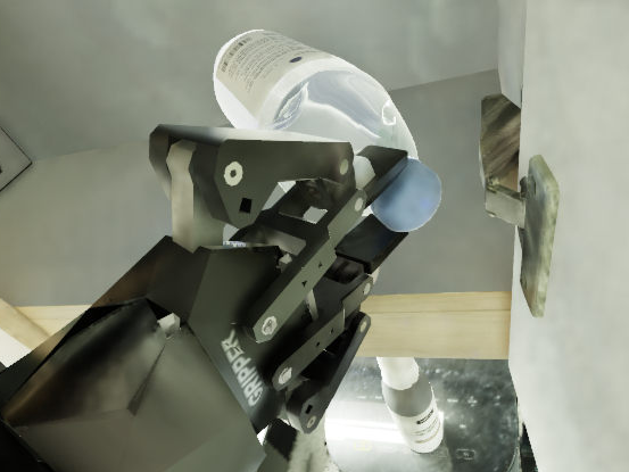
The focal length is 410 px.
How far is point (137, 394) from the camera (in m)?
0.09
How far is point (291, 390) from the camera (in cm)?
17.3
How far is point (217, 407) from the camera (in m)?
0.10
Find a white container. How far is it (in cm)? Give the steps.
Position in the image: (416, 391)
Edge pixels: (389, 409), (434, 396)
Size in pixels = √((434 - 389)² + (409 - 396)²) = 47 px
Actual size ≈ 5.1 cm
Depth = focal length × actual size / size in pixels = 410 × 5.1 / 47 = 44.5 cm
